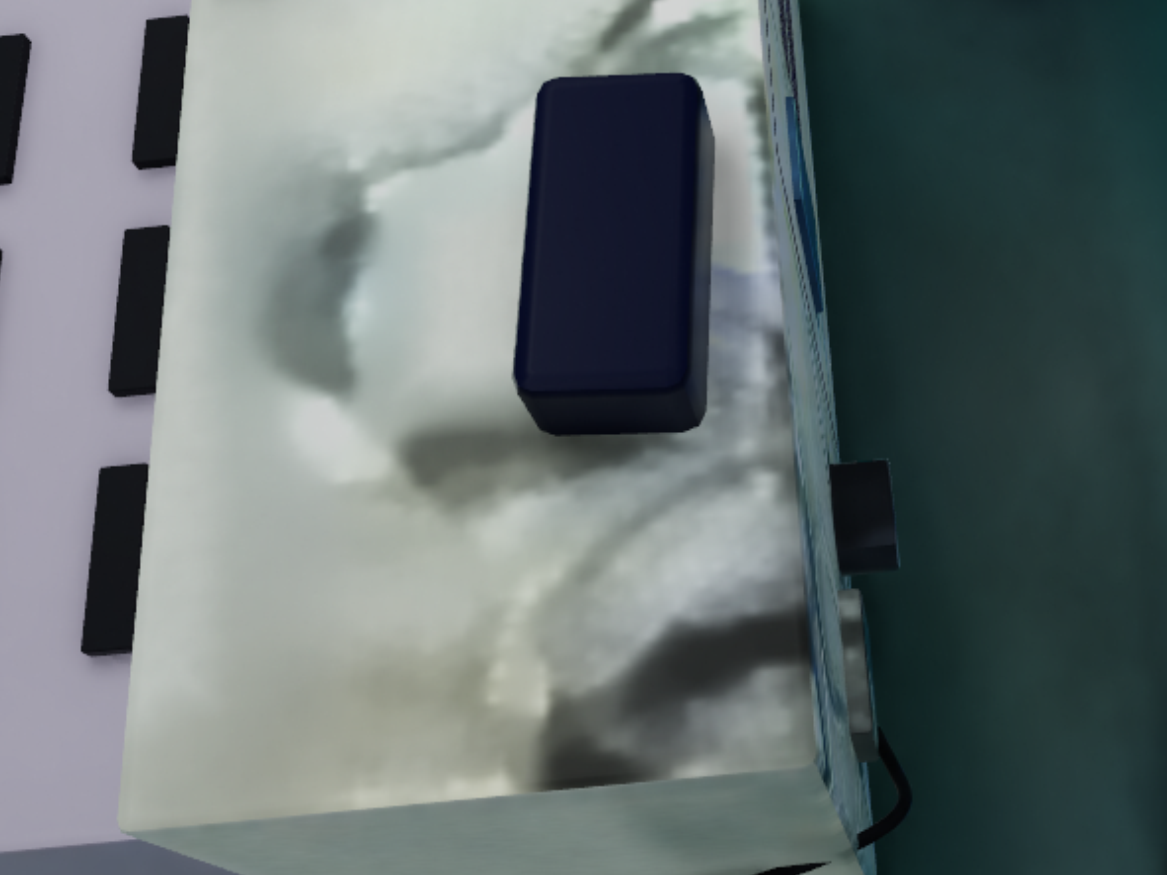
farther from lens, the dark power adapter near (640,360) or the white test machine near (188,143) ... white test machine
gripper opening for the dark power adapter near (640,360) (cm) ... 5.0
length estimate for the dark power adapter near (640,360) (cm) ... 9.7
